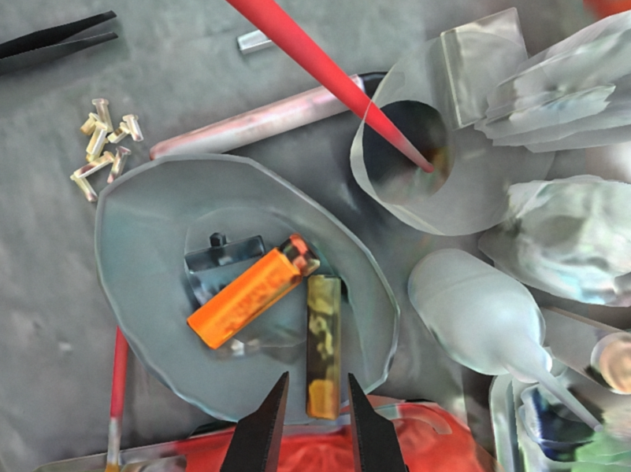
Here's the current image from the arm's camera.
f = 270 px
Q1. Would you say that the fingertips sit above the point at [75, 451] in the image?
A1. yes

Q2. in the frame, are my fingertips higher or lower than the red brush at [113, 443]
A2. higher

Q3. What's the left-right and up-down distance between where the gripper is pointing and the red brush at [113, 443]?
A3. left 12.3 cm, down 6.2 cm

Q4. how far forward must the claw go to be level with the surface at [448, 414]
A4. approximately 3.3 cm

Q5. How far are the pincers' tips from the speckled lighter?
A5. approximately 1.6 cm

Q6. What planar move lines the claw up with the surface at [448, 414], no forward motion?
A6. right 8.2 cm, down 5.4 cm

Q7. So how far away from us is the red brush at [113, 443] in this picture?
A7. approximately 16.2 cm

